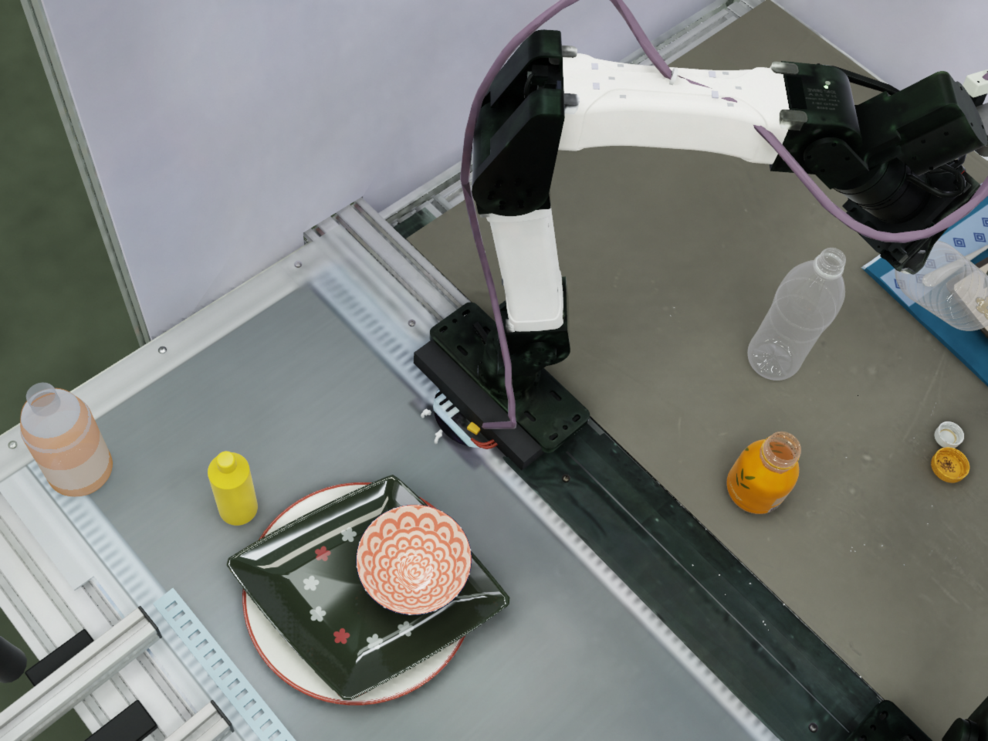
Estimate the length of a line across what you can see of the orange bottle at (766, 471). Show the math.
True size ≈ 6.4 cm
Opposite edges: (741, 452), (791, 490)
Size in pixels = √((791 − 741)² + (490 − 452)²) = 63 px
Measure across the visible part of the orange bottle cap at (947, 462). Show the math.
True size ≈ 4.0 cm
Opposite edges: (937, 452), (963, 478)
Size in pixels = √((963 − 937)² + (478 − 452)²) = 37 px
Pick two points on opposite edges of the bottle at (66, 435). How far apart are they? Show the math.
True size ≈ 6.6 cm
Opposite edges: (33, 456), (94, 419)
Size in pixels = √((94 − 33)² + (456 − 419)²) = 71 px
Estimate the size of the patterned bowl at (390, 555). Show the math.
True size ≈ 11.1 cm
Opposite edges: (356, 559), (471, 559)
Size in pixels = 471 − 356 = 115 px
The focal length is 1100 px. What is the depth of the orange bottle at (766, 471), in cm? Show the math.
Depth = focal length × true size ÷ size in pixels = 1100 × 6.4 ÷ 63 = 111.7 cm
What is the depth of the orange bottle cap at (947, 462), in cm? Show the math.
Depth = focal length × true size ÷ size in pixels = 1100 × 4.0 ÷ 37 = 118.9 cm
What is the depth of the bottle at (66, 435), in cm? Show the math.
Depth = focal length × true size ÷ size in pixels = 1100 × 6.6 ÷ 71 = 102.3 cm
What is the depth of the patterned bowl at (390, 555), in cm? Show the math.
Depth = focal length × true size ÷ size in pixels = 1100 × 11.1 ÷ 115 = 106.2 cm
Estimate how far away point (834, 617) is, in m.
1.153
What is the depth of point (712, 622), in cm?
113.3
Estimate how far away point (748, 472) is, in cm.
115.5
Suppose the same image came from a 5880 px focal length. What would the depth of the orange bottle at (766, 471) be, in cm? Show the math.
Depth = focal length × true size ÷ size in pixels = 5880 × 6.4 ÷ 63 = 597.3 cm
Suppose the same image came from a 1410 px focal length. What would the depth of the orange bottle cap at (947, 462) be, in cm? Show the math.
Depth = focal length × true size ÷ size in pixels = 1410 × 4.0 ÷ 37 = 152.4 cm
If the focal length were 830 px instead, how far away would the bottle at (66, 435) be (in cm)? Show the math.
Depth = focal length × true size ÷ size in pixels = 830 × 6.6 ÷ 71 = 77.2 cm
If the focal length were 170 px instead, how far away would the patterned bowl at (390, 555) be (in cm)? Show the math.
Depth = focal length × true size ÷ size in pixels = 170 × 11.1 ÷ 115 = 16.4 cm
